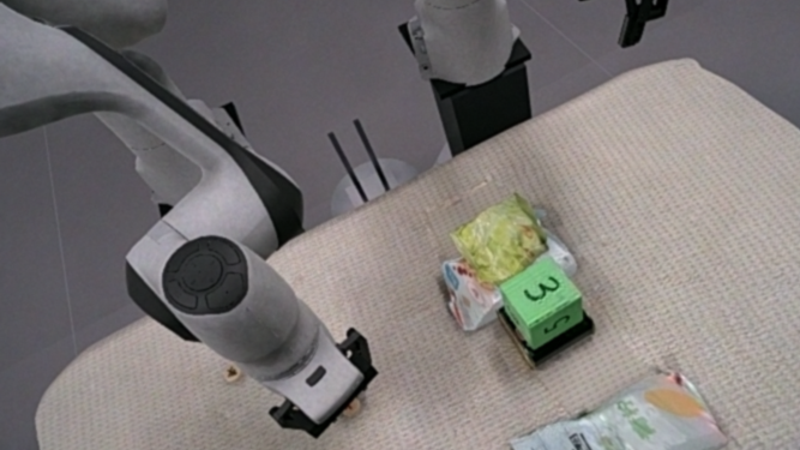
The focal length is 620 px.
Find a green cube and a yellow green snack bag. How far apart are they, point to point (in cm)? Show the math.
Green cube: at (537, 304), depth ≈ 70.9 cm
Yellow green snack bag: at (501, 250), depth ≈ 81.0 cm
Gap across the image ≈ 7.5 cm
Depth gap = 81.0 - 70.9 = 10.1 cm
Total distance = √(gap across the image² + depth gap²) = √(7.5² + 10.1²) = 12.6 cm
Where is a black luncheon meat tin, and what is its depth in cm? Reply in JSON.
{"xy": [506, 322], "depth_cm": 78.1}
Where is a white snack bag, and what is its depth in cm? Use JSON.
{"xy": [651, 411], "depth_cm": 72.1}
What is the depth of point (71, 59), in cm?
47.7
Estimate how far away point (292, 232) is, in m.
0.62
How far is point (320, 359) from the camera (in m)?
0.60
